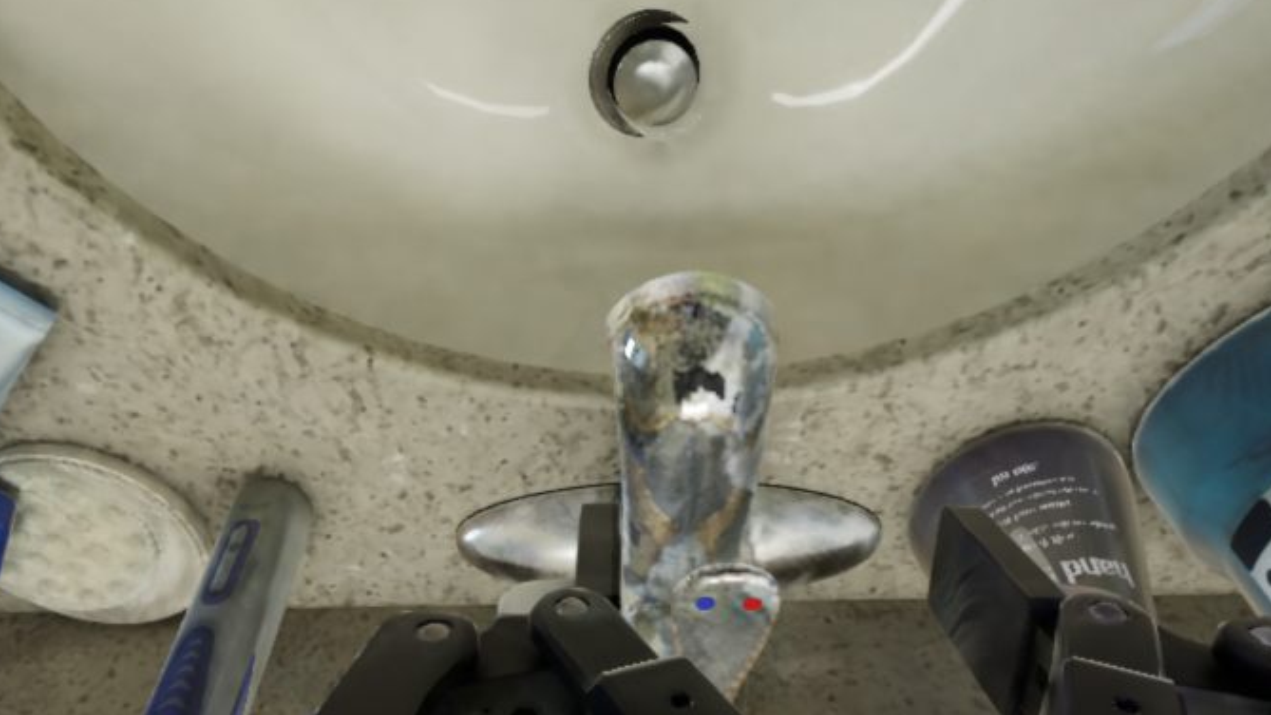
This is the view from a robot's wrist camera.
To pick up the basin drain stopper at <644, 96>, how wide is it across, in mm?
~35 mm

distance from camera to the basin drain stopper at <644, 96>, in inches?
~14.7 in

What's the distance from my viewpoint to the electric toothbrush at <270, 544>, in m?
~0.304 m

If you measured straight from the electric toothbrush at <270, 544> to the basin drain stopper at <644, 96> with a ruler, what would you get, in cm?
~23.6 cm

